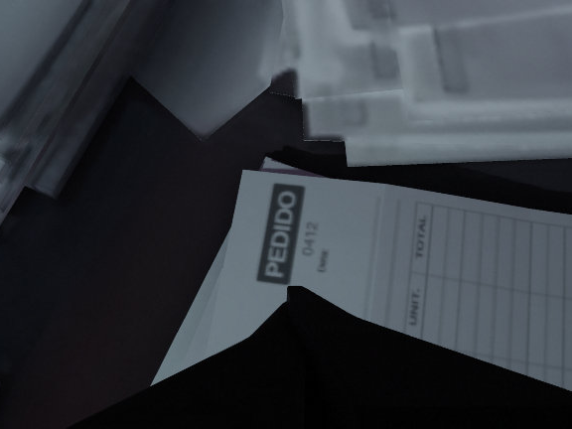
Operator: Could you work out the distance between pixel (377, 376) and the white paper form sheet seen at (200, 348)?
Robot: around 0.187 meters
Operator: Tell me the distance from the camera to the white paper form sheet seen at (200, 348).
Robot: around 0.248 meters
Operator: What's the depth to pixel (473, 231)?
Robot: around 0.262 meters
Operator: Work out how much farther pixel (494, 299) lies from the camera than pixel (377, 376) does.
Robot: around 0.187 meters
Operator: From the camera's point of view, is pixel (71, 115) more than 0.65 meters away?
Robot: no
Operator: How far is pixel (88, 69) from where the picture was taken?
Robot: around 0.278 meters
